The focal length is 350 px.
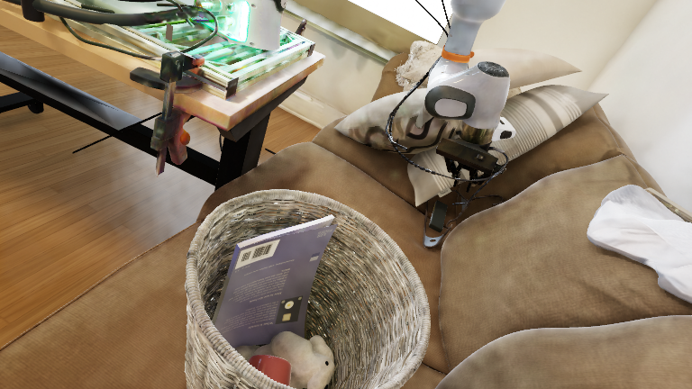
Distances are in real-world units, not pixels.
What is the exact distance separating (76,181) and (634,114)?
2054mm

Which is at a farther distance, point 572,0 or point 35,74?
point 572,0

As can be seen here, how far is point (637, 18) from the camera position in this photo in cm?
157.7

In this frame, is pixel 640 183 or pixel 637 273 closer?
pixel 637 273

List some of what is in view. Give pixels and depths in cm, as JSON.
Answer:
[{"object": "white cloth", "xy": [638, 220], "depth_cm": 58.0}, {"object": "purple book", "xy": [277, 266], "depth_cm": 46.7}]

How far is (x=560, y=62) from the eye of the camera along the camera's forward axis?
119.0cm

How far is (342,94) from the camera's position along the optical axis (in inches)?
87.28

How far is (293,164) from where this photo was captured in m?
1.051

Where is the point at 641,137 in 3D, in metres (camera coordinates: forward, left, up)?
(1.158, -0.975, 0.188)

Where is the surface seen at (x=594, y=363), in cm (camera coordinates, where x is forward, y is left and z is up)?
(42.6, -30.1, -20.5)

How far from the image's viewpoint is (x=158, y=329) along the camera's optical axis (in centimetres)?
53.5

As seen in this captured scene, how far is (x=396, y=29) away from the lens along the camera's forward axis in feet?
7.025

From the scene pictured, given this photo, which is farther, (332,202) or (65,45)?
(65,45)

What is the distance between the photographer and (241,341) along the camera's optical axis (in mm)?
525

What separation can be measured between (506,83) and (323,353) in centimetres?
64.7

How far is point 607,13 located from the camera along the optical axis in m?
1.605

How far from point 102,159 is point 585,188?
5.477 ft

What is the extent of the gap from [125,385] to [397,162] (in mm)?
1046
